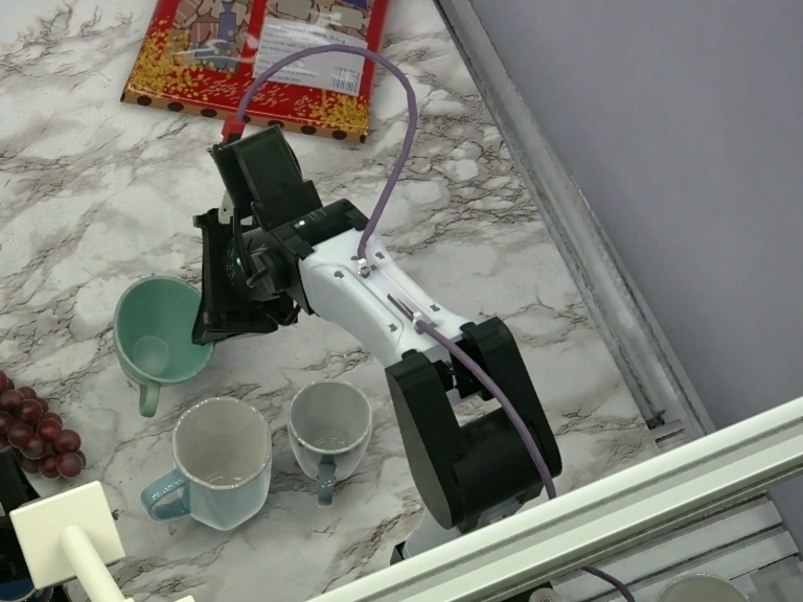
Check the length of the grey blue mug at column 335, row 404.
0.11 m.

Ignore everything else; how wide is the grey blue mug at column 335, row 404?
0.06 m.

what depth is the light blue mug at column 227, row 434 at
2.47 m.

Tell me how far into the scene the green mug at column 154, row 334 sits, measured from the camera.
2.50 m.

